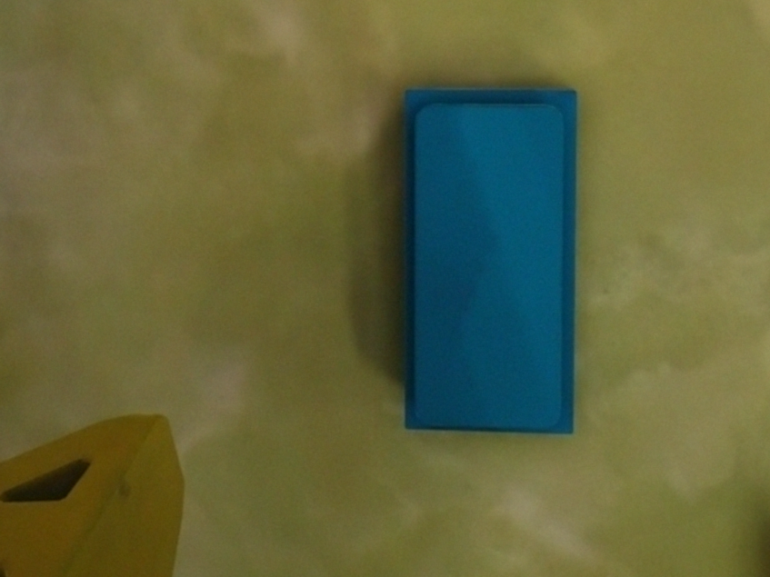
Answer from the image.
The along-axis distance from the fingertips to point 216,204 works out to 4.0 in.
Relative to the end effector, point 216,204 falls on the left.
The lateral move that lines the hand up with point 705,133 is 1.8 in to the right.
In the photo, point 696,197 is found to the right of the gripper.
From the lens, point 696,197 is about 8.3 in away.
Along where the gripper points, the separation between its tips and point 705,133 is 4.1 in.
